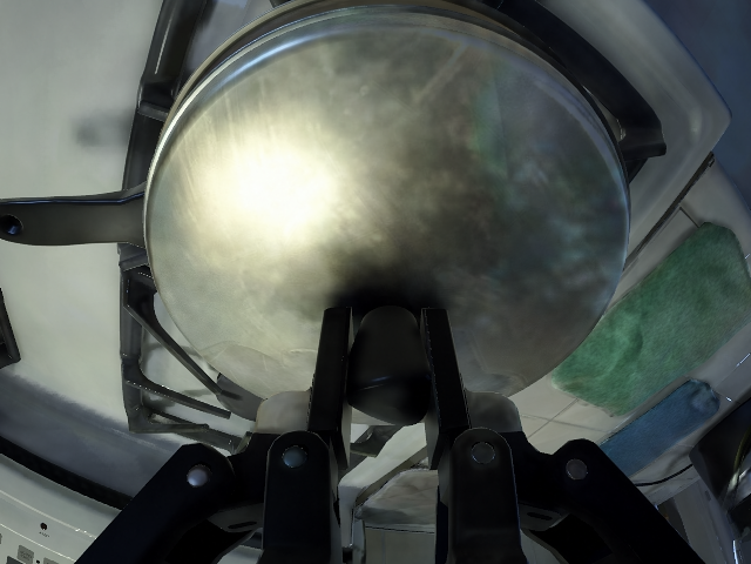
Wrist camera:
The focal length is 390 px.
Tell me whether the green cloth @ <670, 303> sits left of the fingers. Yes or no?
no
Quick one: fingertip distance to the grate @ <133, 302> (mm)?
The distance from the fingertips to the grate @ <133, 302> is 194 millimetres.
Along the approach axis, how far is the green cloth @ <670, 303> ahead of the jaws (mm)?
Only counting the approach direction, the green cloth @ <670, 303> is forward of the fingertip plane by 101 millimetres.
